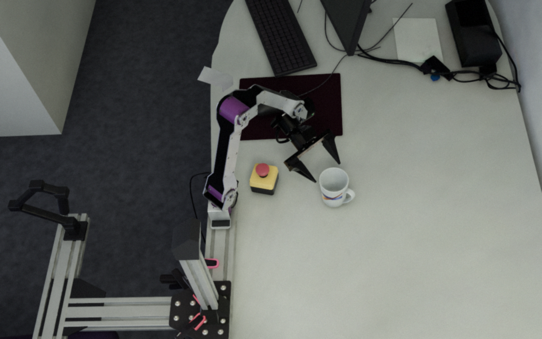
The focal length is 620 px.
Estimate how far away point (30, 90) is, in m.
2.726
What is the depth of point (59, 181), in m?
2.846
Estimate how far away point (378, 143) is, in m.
1.901
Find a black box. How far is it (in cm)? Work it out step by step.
Pixel: (471, 22)
Edges: (454, 43), (492, 32)
Size in the image = sqrt((492 - 454)^2 + (43 - 32)^2) = 40 px
Real size ≈ 12.7 cm
Depth = focal length * real size / size in the image = 620 * 12.7 / 40 = 196.8 cm
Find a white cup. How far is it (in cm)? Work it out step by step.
Pixel: (337, 180)
Edges: (321, 191), (348, 181)
Size in the image = sqrt((348 - 321)^2 + (191 - 181)^2) = 29 px
Real size ≈ 8.4 cm
Depth = focal length * real size / size in the image = 620 * 8.4 / 29 = 179.6 cm
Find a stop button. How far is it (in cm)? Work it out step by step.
Pixel: (259, 179)
Edges: (251, 175), (277, 182)
Size in the image = sqrt((277 - 251)^2 + (182 - 175)^2) = 27 px
Real size ≈ 8.4 cm
Depth = focal length * real size / size in the image = 620 * 8.4 / 27 = 192.9 cm
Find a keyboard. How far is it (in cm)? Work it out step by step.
Pixel: (294, 55)
Edges: (260, 41), (299, 25)
Size in the image = sqrt((299 - 260)^2 + (41 - 25)^2) = 42 px
Real size ≈ 15.1 cm
Depth = focal length * real size / size in the image = 620 * 15.1 / 42 = 222.9 cm
